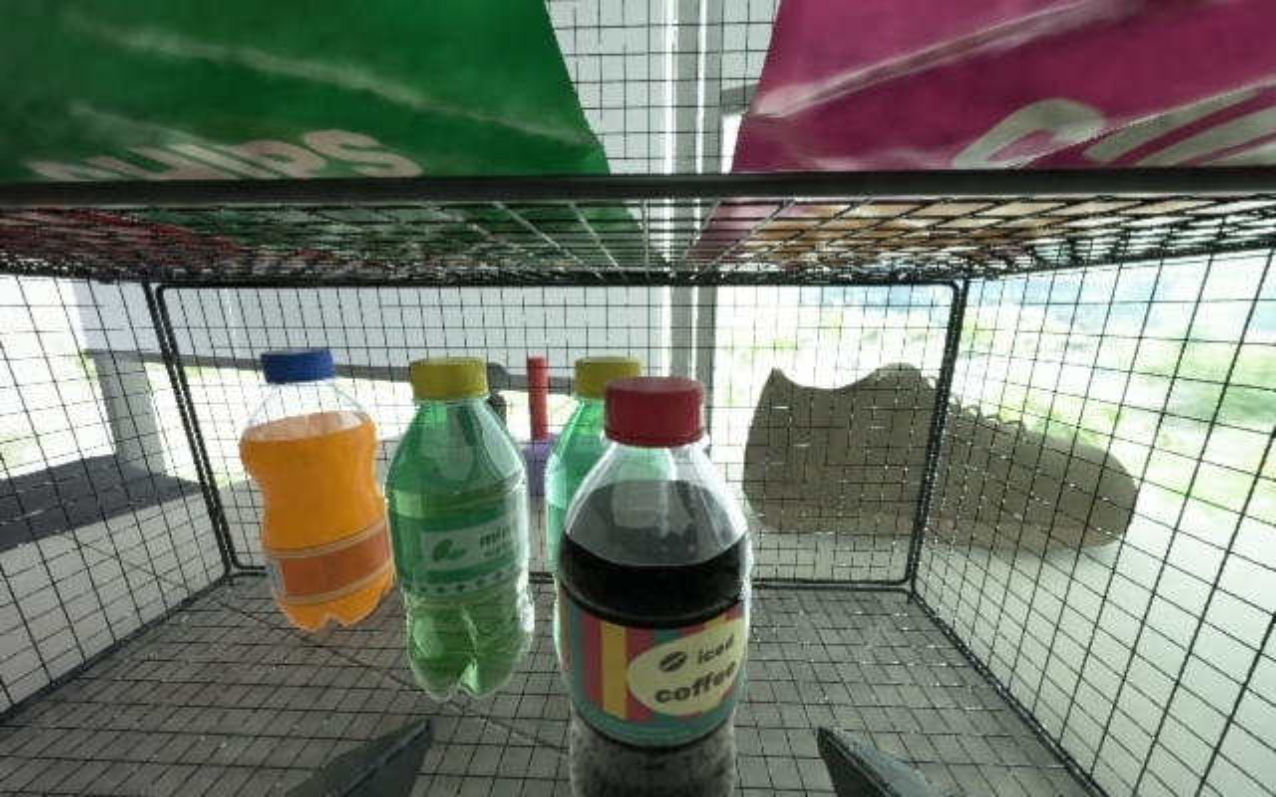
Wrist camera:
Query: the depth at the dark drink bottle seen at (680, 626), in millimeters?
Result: 109 mm
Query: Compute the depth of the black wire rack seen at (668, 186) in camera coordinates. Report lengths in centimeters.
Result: 6.2 cm
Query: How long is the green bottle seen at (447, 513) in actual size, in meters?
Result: 0.136 m
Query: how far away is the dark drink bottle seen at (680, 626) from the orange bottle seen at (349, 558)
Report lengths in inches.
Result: 8.7 in
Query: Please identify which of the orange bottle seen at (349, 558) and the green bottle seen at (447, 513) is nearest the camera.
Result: the green bottle
